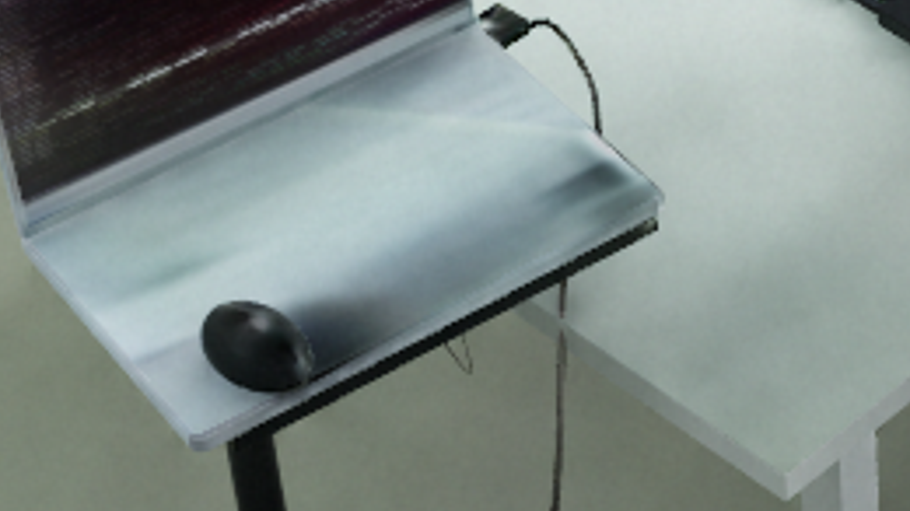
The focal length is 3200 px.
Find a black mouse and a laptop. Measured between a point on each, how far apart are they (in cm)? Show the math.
Black mouse: at (253, 330), depth: about 196.0 cm
Laptop: at (260, 75), depth: about 214.6 cm
Gap across the image: about 14.5 cm
Depth gap = 214.6 - 196.0 = 18.6 cm
Total distance = sqrt(gap across the image^2 + depth gap^2) = sqrt(14.5^2 + 18.6^2) = 23.6 cm
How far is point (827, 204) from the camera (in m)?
2.27
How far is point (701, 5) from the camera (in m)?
2.46
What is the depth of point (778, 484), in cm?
207.5
